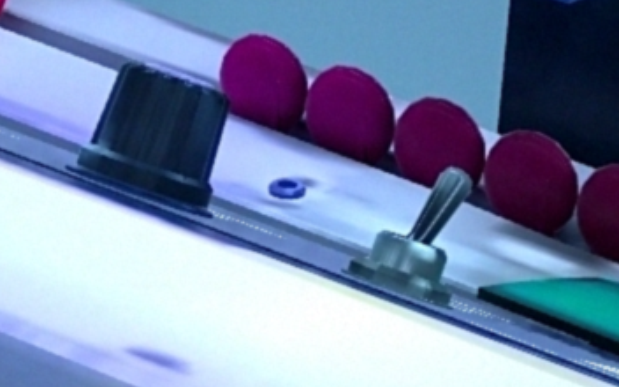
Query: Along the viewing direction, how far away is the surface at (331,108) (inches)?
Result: 32.9
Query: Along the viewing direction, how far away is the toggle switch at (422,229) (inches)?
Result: 27.7
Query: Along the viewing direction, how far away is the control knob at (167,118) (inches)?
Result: 28.5
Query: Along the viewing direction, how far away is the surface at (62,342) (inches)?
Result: 25.5
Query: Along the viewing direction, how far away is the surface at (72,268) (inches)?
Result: 26.4
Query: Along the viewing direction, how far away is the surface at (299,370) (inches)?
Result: 25.4
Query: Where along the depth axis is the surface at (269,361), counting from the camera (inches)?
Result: 25.4
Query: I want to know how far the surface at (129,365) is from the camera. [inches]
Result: 25.3
